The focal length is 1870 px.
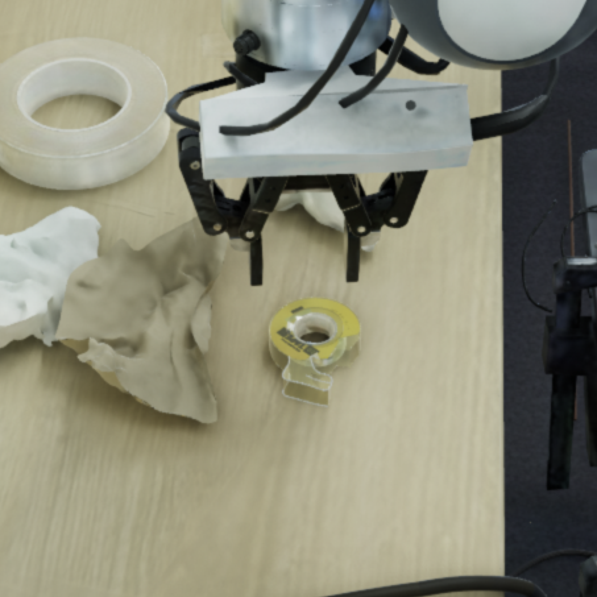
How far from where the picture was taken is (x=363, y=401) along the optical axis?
1.115 metres

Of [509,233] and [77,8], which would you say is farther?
[509,233]

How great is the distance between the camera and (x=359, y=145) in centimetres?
90.2

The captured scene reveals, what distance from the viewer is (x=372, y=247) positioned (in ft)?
3.928

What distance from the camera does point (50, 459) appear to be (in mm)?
1086

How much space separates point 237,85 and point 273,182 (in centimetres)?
6.3

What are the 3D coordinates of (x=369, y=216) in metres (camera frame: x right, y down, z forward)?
(0.040, -0.046, 1.053)

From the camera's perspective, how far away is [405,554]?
40.64 inches

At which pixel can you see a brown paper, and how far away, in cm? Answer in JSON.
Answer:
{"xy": [107, 307], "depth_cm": 114.4}

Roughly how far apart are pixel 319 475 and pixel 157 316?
0.154m

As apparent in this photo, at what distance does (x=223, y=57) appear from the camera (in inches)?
53.59

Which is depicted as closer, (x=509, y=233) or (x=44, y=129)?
(x=44, y=129)

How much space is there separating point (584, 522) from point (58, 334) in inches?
43.46

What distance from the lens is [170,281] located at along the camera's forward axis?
1.170 metres

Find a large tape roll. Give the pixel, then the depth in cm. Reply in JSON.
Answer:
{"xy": [88, 153], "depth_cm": 123.9}

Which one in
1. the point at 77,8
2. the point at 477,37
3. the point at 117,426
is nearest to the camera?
the point at 477,37

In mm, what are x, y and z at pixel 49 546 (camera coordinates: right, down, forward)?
(-139, 138, 1040)

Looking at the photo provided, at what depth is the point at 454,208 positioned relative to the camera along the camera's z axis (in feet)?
4.062

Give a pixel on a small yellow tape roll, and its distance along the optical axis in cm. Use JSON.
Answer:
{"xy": [307, 360], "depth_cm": 111.8}

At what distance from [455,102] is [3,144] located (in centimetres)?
43.6
